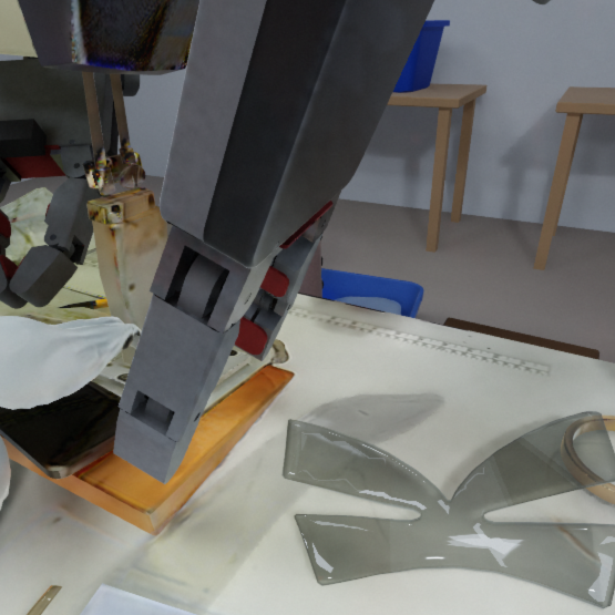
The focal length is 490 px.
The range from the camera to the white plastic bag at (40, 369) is 0.274 m.
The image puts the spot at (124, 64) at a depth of 0.332 m.
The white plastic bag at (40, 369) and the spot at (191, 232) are 0.149 m apart.
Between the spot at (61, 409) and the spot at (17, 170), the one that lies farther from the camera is the spot at (17, 170).
